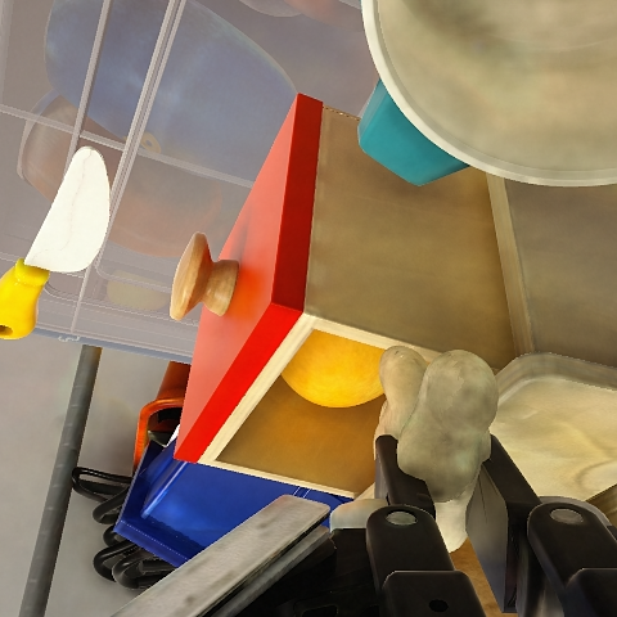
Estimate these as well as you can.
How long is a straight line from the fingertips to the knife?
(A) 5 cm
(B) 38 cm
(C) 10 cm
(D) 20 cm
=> D
